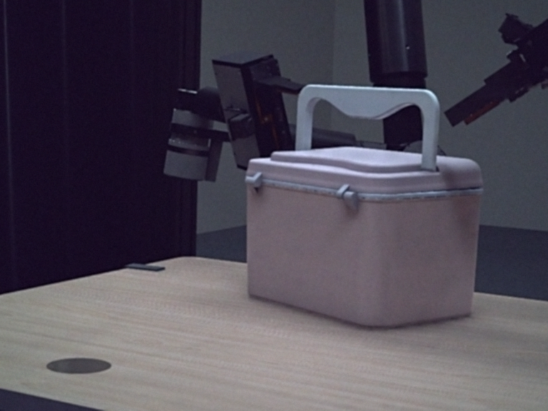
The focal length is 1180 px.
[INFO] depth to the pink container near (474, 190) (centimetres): 115
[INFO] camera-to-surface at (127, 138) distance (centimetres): 285
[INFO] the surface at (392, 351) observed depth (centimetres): 102
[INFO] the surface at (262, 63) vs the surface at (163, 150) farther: surface at (163, 150)
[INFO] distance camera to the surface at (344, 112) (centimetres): 121
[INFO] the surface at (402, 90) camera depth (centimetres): 115
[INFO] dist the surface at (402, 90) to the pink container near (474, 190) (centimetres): 12
